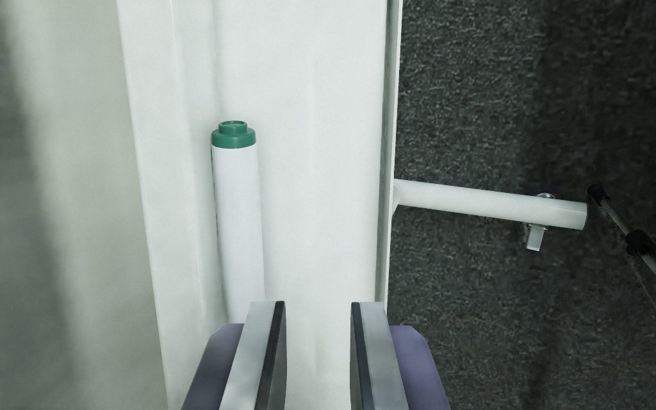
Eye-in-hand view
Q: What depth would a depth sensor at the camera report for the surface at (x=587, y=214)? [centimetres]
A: Its depth is about 74.2 cm.
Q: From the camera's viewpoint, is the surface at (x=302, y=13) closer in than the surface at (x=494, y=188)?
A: Yep
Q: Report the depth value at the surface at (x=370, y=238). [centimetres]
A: About 22.5 cm from the camera.
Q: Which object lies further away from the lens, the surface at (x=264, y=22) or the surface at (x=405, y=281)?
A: The surface at (x=405, y=281) sits farther back.
